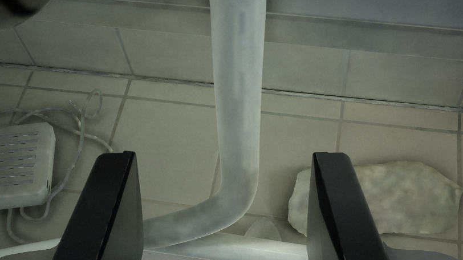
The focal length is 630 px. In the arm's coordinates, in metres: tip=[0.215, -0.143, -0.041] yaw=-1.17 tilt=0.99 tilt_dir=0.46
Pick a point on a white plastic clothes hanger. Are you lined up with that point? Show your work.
White plastic clothes hanger: pixel (183, 240)
Going straight down, the gripper lands at: (226, 207)
Gap right in the picture ≈ -0.010 m
Gap up in the picture ≈ -0.001 m
Picture right, in the arm's axes = (cos(yaw), sin(yaw)) = (cos(-1.17), sin(-1.17)) = (0.390, -0.921)
Picture up, in the arm's axes = (-sin(yaw), cos(yaw)) = (0.921, 0.390)
Move = gap right × picture right + gap up × picture up = -0.010 × (0.390, -0.921) + (-0.001) × (0.921, 0.390) = (-0.005, 0.009) m
Target = tip + move = (0.215, -0.143) + (-0.005, 0.009) = (0.210, -0.134) m
Distance to move = √((-0.005)² + 0.009²) = 0.010 m
Lined up (within 0.02 m)? 0.010 < 0.02, so yes
